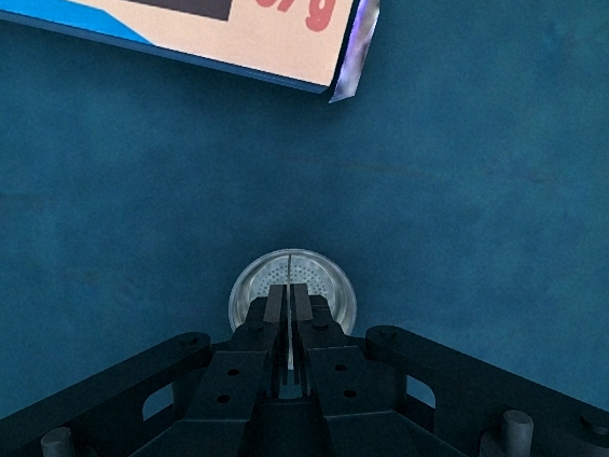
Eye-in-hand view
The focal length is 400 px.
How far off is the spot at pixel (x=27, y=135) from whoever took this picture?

18.1 cm.

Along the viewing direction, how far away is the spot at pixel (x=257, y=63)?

13.8 cm.

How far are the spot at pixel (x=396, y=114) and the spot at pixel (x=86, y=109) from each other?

14.0 cm.

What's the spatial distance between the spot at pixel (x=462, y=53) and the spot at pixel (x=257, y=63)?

9.7 cm.

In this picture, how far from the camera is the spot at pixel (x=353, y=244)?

19.6 cm.

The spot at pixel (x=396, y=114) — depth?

18.3 cm.

